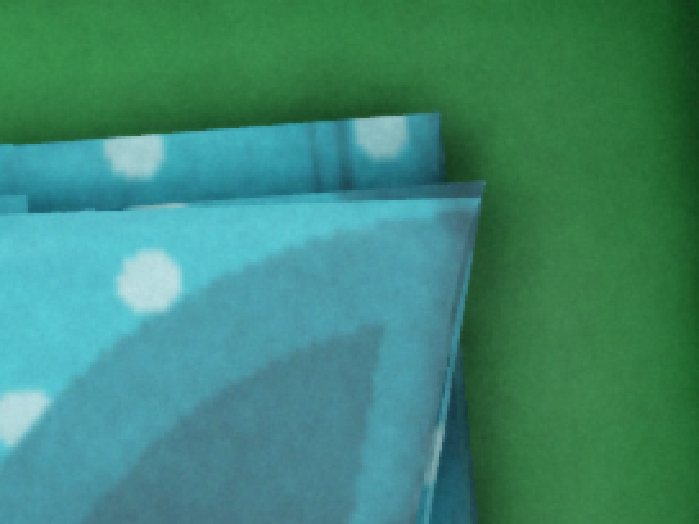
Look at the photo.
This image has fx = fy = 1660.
If I'm looking through this camera, how far away is point x=451, y=91 in cm? Answer in JSON.
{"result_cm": 25.2}
Distance, point x=222, y=229 to point x=684, y=101 in cm? Answer in JSON.
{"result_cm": 7.6}
What's the camera's distance to point x=355, y=142 in cm? Answer in JSON.
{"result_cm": 24.3}
distance point x=499, y=47 and point x=253, y=476
I need it in cm. Answer in JSON.
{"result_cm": 7.6}
